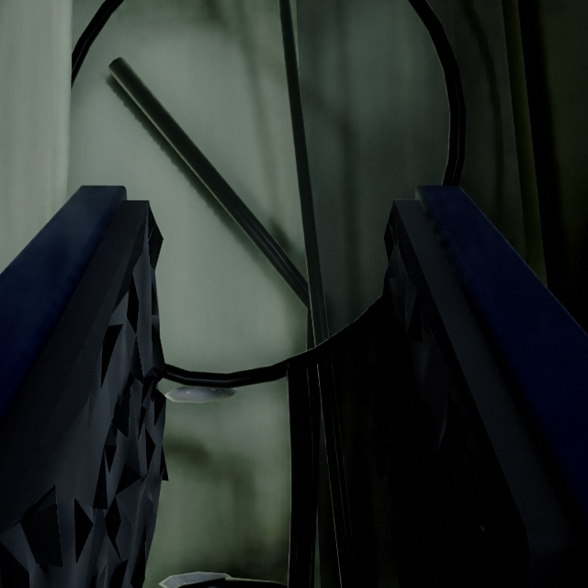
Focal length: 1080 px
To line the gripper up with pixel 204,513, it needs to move 8mm left.
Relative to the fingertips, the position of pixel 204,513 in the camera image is lower.
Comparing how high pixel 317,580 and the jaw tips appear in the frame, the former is lower.
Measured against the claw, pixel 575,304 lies right.
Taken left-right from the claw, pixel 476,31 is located 23mm right.
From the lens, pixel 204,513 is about 119mm away.
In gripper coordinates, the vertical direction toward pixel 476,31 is up.
